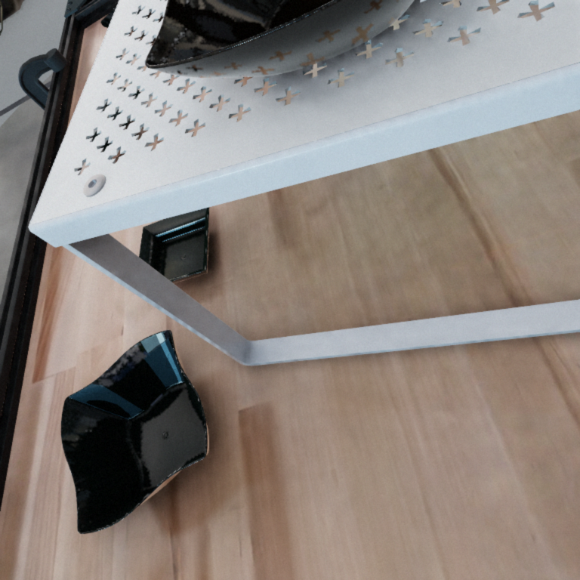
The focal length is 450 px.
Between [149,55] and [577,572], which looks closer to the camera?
[149,55]

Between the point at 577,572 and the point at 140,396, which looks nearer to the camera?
the point at 577,572

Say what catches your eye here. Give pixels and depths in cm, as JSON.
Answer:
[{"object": "white perforated shelf stand", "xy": [340, 136], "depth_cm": 11.3}]

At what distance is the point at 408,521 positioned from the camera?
20.4 centimetres

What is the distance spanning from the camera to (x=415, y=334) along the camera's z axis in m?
0.24

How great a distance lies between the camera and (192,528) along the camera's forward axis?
244mm

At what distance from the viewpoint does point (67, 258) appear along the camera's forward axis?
0.41 meters

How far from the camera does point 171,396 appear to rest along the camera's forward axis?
0.29 m

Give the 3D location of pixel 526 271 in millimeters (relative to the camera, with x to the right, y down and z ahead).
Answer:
(124, -10, 234)

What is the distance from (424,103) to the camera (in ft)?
0.35

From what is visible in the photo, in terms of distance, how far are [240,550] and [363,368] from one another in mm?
113

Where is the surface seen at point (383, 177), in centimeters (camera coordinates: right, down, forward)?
(6.3, -7.6, 30.3)

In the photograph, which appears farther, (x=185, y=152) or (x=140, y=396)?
(x=140, y=396)

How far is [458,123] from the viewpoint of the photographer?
0.349 ft

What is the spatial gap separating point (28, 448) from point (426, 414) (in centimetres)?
27.9

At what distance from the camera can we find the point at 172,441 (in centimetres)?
27.3

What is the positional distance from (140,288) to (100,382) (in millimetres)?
112
